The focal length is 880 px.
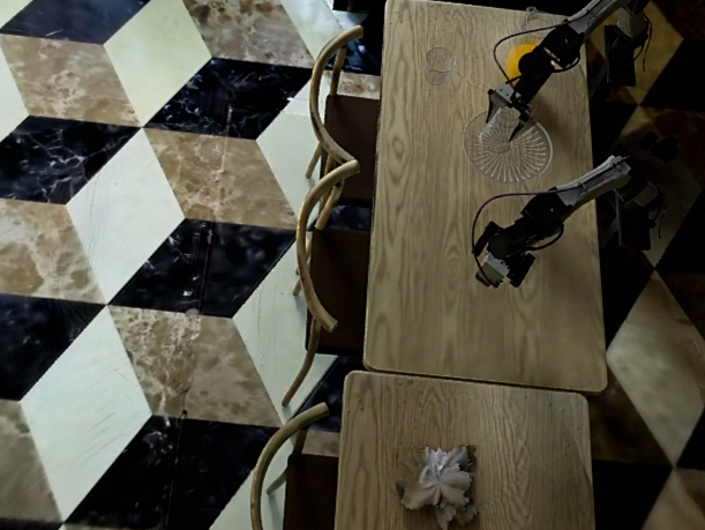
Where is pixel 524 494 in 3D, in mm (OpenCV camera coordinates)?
(393, 526, 2006)

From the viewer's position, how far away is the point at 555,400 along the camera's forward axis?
83.74 inches

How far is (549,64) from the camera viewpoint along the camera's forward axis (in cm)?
215.9

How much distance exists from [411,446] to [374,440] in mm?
87

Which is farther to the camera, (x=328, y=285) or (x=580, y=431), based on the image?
(x=328, y=285)

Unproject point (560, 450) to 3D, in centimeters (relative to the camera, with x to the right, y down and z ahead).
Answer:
(48.7, 43.6, 206.7)

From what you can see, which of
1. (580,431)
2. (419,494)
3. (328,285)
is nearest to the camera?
(419,494)

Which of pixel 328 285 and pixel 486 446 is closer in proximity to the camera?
pixel 486 446

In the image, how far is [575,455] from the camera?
2066mm

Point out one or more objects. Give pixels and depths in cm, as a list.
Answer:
- wooden chair (305, 527): 216.6 cm

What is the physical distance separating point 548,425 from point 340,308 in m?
0.680

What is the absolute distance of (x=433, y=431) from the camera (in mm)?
2053

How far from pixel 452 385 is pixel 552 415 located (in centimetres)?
24.5

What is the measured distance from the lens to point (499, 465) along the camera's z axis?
2032 mm

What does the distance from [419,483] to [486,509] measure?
170 mm

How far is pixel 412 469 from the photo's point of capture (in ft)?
6.454

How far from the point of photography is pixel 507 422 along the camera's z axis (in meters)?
2.086

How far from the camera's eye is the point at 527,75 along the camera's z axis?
214.9 cm
